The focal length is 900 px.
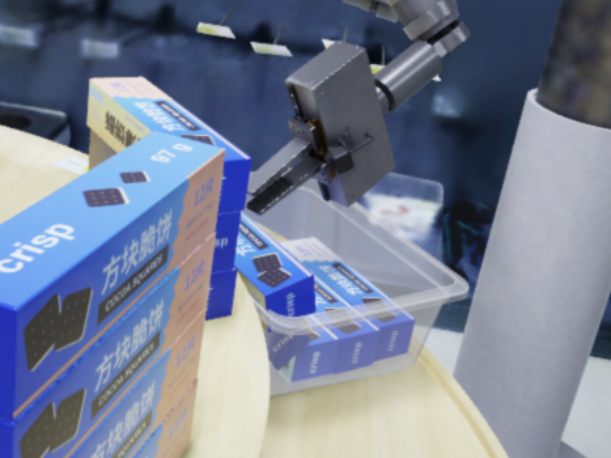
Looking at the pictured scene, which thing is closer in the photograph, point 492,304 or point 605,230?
point 605,230

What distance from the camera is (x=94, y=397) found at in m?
0.445

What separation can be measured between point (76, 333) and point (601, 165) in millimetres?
734

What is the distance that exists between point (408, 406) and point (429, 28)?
431 mm

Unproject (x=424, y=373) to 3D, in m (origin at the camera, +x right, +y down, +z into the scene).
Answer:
(0.135, 0.163, 1.028)

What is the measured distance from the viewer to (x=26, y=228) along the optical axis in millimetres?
408

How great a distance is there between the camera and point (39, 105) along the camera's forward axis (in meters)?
2.557

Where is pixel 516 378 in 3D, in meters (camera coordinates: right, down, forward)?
(0.259, 0.184, 1.117)

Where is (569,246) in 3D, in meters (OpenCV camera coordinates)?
(0.302, 0.020, 1.035)

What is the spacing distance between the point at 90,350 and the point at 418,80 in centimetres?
68.5

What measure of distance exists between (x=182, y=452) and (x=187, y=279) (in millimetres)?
149

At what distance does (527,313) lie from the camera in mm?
1081

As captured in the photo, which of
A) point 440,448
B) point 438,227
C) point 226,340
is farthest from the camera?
point 438,227

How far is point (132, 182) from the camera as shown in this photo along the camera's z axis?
47.1 cm

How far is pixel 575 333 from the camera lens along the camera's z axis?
1.089 meters

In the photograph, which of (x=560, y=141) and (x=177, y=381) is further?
(x=560, y=141)

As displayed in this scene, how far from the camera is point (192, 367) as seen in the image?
1.934 ft

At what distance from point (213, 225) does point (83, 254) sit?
166mm

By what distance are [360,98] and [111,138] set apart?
0.957 ft

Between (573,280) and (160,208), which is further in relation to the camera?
(573,280)

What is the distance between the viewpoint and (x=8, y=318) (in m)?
0.351

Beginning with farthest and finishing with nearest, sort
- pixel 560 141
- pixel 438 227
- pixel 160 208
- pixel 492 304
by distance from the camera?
pixel 438 227 → pixel 492 304 → pixel 560 141 → pixel 160 208

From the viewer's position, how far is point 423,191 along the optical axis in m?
2.349
